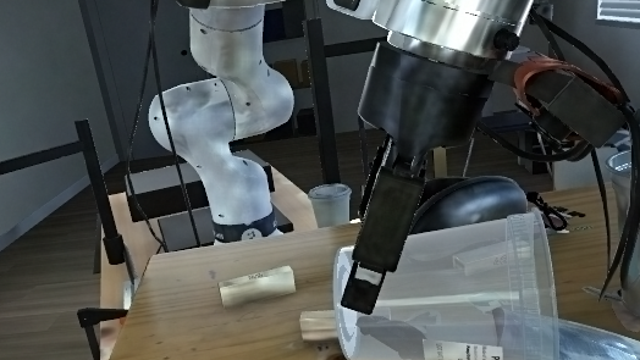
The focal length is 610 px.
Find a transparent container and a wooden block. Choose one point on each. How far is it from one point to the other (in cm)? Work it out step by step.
Transparent container: at (424, 314), depth: about 39.5 cm
Wooden block: at (249, 287), depth: about 60.8 cm
Offset in the image plane: about 12.2 cm
Depth offset = 60.8 - 39.5 = 21.3 cm
Distance = sqrt(offset in the image plane^2 + depth offset^2) = sqrt(12.2^2 + 21.3^2) = 24.5 cm
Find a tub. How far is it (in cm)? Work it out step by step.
Location: (331, 206)
Opposite edges: (312, 207), (349, 202)
Size in pixels = sqrt((349 - 312)^2 + (207 - 202)^2) = 37 px
Physical size: about 7.6 cm
Distance = focal length * physical size / size in pixels = 610 * 7.6 / 37 = 125.3 cm
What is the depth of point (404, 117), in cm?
36.1
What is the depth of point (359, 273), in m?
0.380
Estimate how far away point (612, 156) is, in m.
0.484
